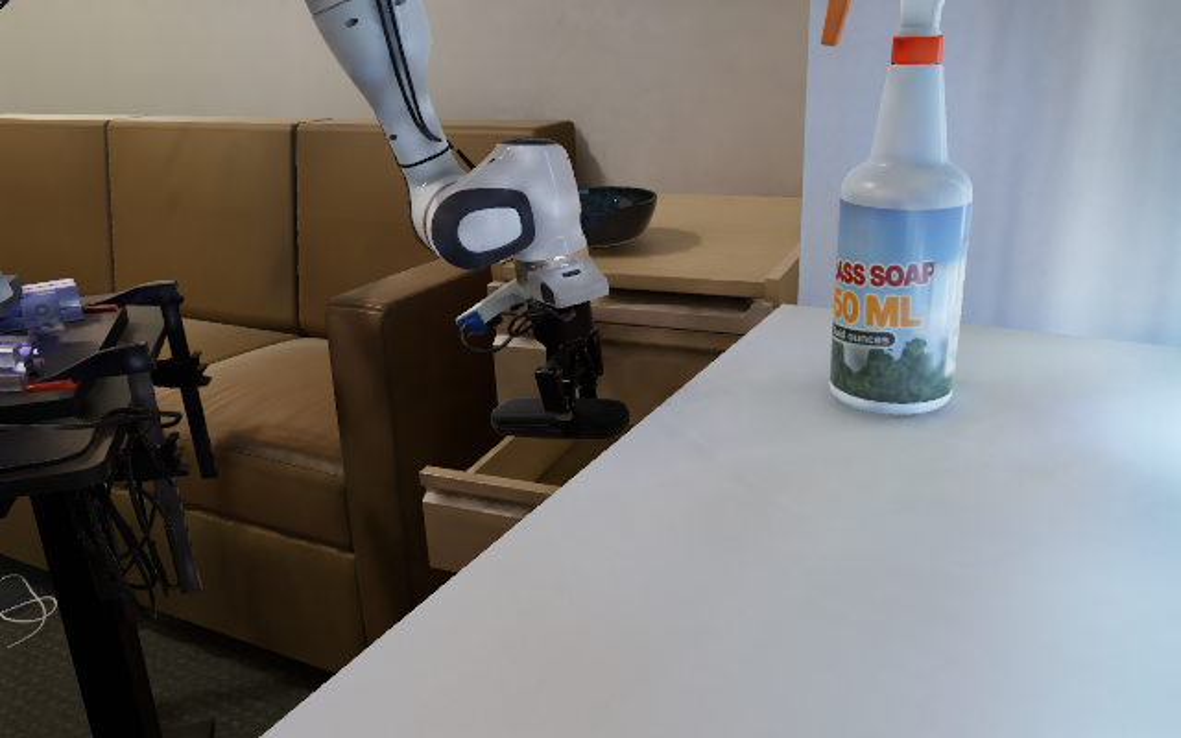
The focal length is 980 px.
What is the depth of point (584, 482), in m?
0.603
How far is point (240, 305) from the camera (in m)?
2.156
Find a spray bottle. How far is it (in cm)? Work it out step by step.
Pixel: (877, 231)
Edges: (889, 412), (916, 64)
Size in the image = √((916 − 889)² + (412 − 64)²) = 349 px
Real size ≈ 22.9 cm
Depth = focal length × real size / size in the image = 980 × 22.9 / 349 = 64.3 cm
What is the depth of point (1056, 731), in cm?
38.7
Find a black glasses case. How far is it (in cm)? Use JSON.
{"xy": [519, 419], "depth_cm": 122.4}
